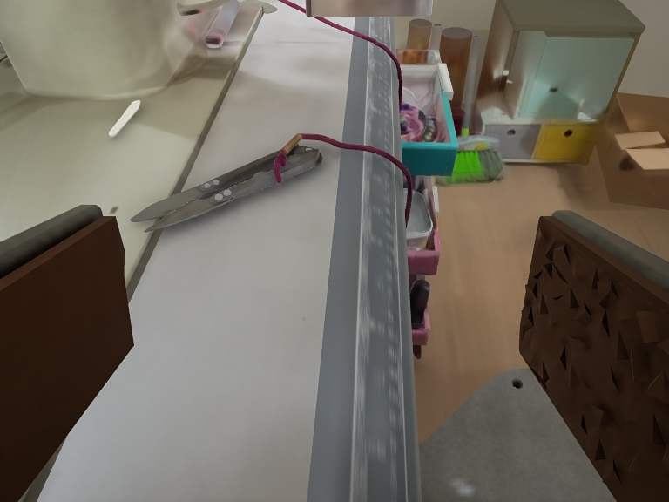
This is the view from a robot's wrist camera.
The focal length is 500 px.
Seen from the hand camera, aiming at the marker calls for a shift up.
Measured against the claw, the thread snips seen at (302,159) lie left.
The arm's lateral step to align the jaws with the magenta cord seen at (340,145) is 0.4 cm to the right.
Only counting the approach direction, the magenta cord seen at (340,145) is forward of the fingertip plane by 20.2 cm.
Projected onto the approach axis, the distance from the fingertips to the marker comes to 32.8 cm.
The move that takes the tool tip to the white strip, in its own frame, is 12.9 cm to the left, 0.3 cm up and 22.1 cm forward.
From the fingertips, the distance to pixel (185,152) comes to 22.0 cm.
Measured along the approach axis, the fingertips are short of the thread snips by 18.7 cm.
